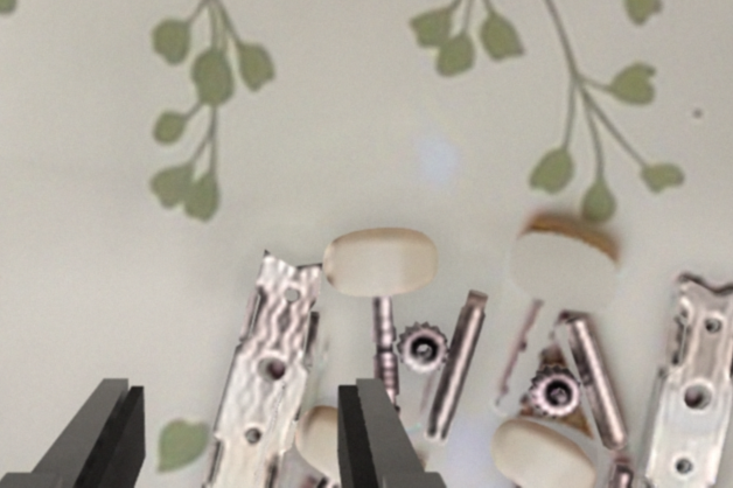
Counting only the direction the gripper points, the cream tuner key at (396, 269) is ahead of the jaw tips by 41 mm.
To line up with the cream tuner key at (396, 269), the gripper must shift right.
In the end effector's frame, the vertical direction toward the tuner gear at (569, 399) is down.
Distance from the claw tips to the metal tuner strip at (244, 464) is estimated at 52 mm.
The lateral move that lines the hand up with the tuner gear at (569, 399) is 67 mm right.
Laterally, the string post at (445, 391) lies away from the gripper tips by 40 mm right.
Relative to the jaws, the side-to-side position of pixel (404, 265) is 31 mm right.
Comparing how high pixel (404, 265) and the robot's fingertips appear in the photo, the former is higher.
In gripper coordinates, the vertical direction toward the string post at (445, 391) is down.
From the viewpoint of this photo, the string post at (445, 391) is 202 mm away.
